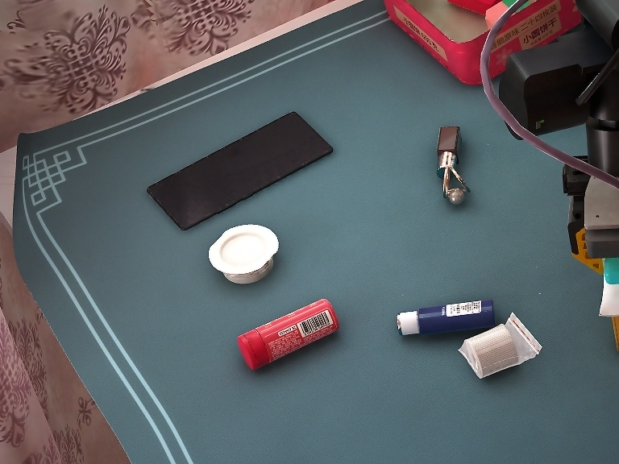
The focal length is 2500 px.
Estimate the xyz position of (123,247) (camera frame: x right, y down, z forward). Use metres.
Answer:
(-0.183, 0.015, 2.459)

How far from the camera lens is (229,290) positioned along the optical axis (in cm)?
238.9

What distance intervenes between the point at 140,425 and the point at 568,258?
430 millimetres

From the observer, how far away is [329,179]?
8.142 ft

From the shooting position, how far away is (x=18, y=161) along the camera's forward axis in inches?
100.40

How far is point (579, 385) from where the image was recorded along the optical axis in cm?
221.9

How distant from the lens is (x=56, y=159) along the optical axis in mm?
2571

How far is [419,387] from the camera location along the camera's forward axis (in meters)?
2.251

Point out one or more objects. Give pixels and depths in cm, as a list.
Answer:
- white bandage roll [496,350]: 222.5 cm
- dark blue bottle [463,312]: 228.0 cm
- red cylindrical container [278,337]: 229.0 cm
- black smartphone [247,155]: 252.6 cm

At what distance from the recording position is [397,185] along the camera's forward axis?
245.7 centimetres

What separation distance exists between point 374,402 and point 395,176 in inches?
11.97

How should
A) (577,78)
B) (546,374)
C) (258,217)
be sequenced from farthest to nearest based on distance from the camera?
(258,217)
(546,374)
(577,78)

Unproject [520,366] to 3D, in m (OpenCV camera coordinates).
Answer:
(0.190, 0.122, 2.248)

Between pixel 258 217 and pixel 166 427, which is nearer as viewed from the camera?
pixel 166 427

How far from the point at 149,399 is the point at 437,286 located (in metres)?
0.290

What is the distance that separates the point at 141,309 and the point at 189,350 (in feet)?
0.263

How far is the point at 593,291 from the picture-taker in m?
2.303

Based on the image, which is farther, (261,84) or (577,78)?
(261,84)
